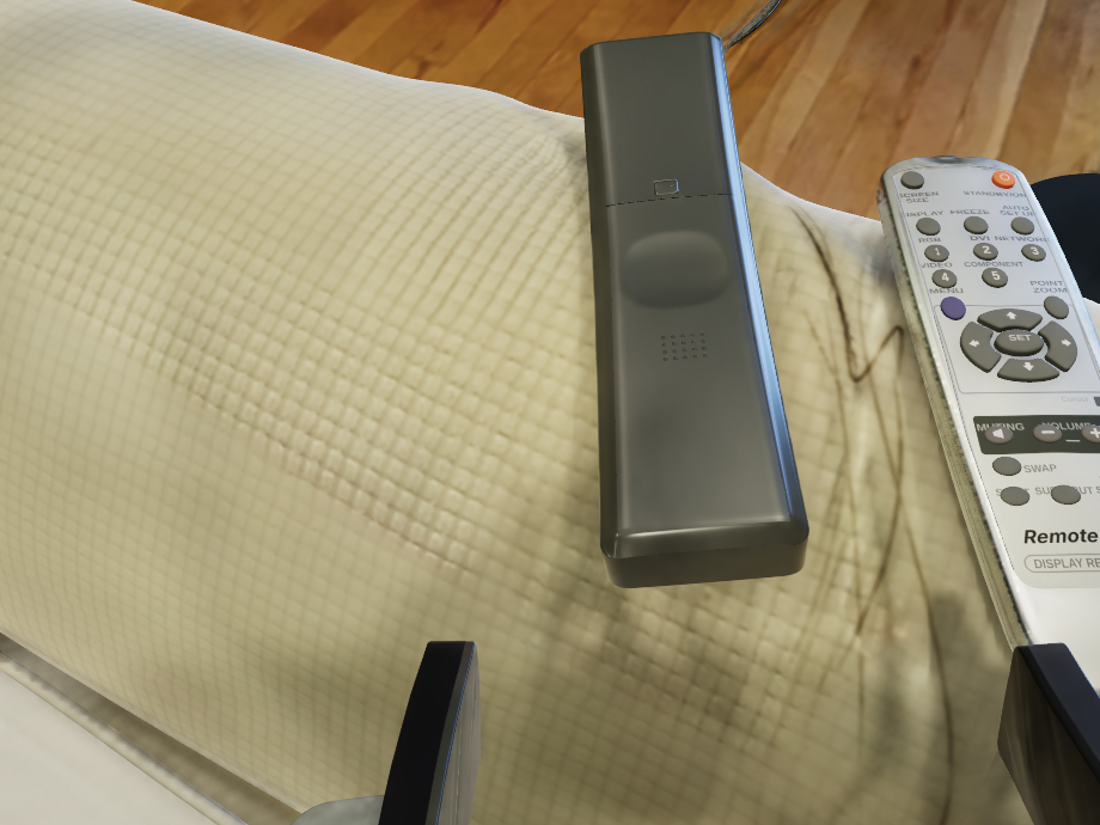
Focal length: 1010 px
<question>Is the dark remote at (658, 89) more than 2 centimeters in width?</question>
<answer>yep</answer>
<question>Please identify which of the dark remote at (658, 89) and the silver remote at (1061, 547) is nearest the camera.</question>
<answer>the silver remote</answer>
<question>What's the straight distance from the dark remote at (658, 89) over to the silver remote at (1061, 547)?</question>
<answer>18.0 centimeters</answer>
